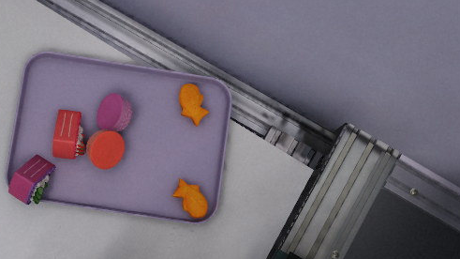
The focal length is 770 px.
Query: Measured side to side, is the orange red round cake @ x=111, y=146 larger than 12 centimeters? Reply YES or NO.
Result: NO
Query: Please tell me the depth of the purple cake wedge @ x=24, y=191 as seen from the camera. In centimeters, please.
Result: around 107.6 centimeters
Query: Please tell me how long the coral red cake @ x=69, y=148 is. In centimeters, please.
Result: around 7.3 centimeters
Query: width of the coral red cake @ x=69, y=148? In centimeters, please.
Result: around 4.4 centimeters
